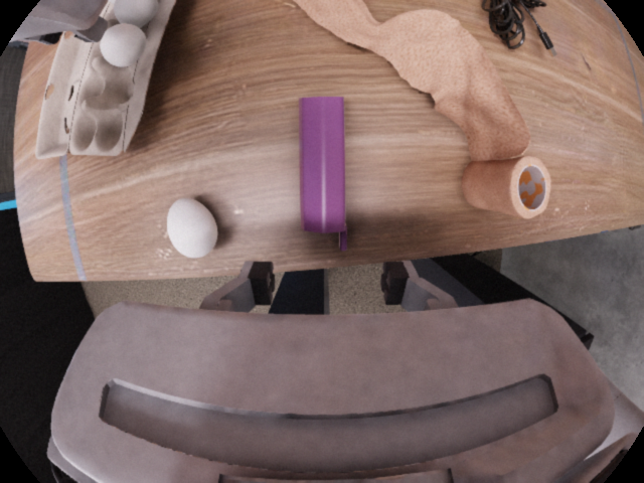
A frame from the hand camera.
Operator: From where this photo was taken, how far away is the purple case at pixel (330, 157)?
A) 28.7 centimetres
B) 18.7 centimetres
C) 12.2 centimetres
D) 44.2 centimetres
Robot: B) 18.7 centimetres
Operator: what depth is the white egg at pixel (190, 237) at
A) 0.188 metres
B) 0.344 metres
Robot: A) 0.188 metres
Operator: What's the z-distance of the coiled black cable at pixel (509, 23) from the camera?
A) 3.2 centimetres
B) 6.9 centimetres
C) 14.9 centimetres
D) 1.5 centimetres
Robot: C) 14.9 centimetres
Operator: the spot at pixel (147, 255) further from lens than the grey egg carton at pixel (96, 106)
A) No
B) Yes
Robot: B) Yes
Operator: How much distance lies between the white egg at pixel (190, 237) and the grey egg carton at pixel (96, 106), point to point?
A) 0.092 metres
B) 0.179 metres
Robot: B) 0.179 metres
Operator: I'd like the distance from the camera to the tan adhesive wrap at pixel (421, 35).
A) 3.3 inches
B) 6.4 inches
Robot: B) 6.4 inches
